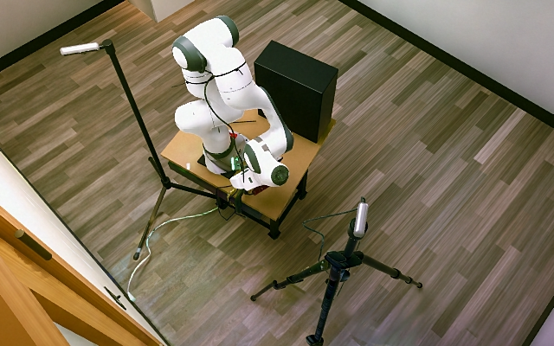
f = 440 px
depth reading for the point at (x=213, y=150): 1.7 m.
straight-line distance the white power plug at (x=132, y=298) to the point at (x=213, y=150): 1.0 m.
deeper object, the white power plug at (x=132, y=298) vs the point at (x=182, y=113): The white power plug at (x=132, y=298).
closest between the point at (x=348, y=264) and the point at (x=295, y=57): The point at (x=348, y=264).
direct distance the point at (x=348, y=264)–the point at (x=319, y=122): 0.7 m.
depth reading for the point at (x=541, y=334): 2.2 m.
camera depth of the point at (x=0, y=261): 0.4 m.
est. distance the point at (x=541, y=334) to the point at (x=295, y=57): 1.8 m.
